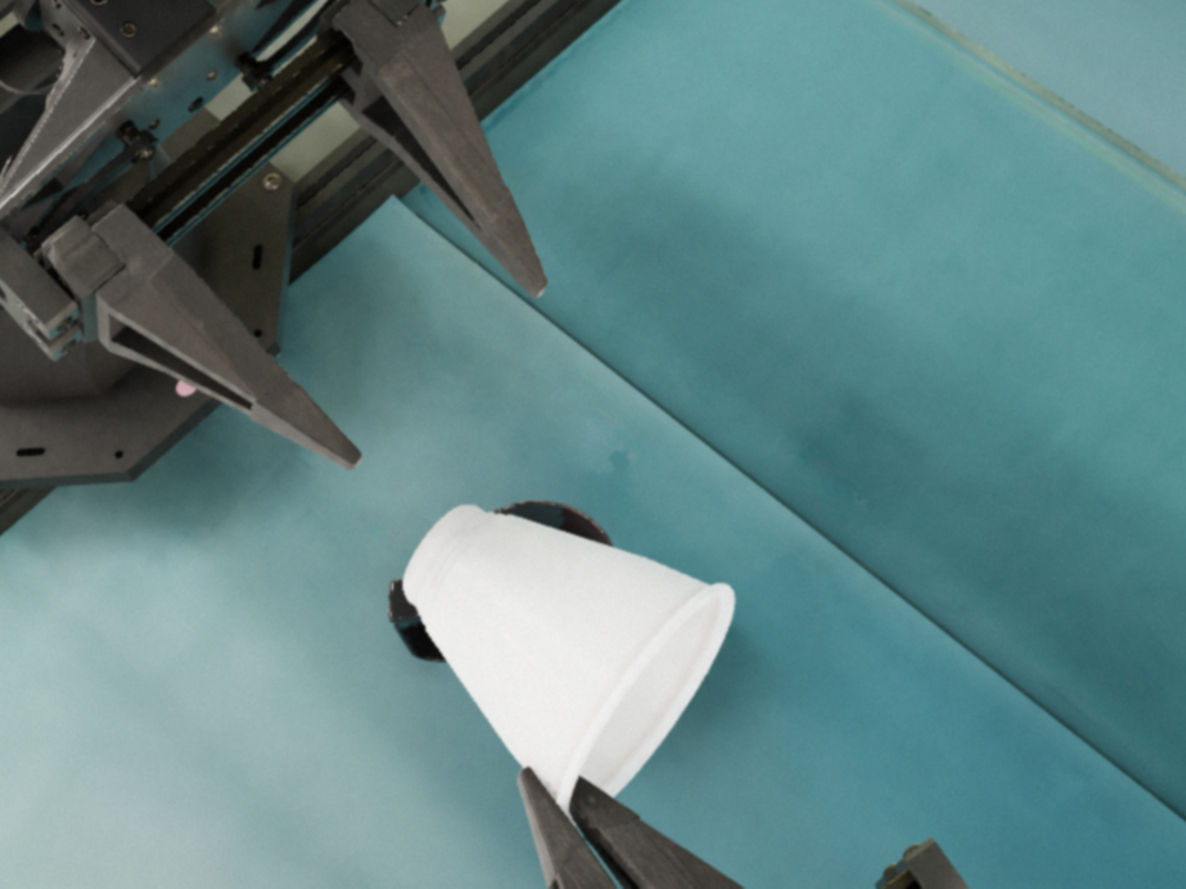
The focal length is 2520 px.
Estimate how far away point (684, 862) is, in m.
0.674
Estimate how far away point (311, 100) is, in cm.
72.7
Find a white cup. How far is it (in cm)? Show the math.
Position in the image: (504, 599)
Edge pixels: (477, 506), (671, 728)
Span in the image = √((671 − 477)² + (728 − 506)²) = 295 px
Actual span ≈ 8.9 cm
Depth = focal length × actual span / span in the image = 2520 × 8.9 / 295 = 76.0 cm
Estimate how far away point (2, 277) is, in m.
0.664
